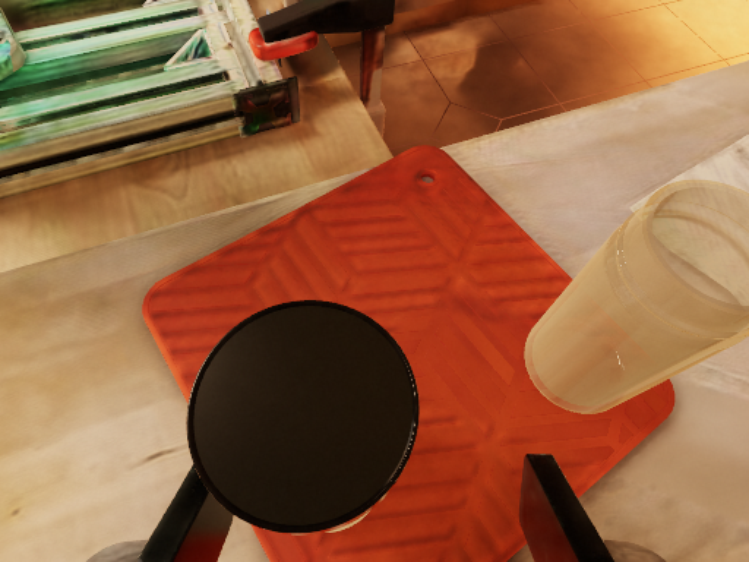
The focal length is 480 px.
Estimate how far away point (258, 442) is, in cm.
10.0
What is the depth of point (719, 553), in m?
0.190
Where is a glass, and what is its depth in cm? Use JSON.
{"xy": [654, 278], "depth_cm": 12.9}
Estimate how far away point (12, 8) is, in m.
0.407
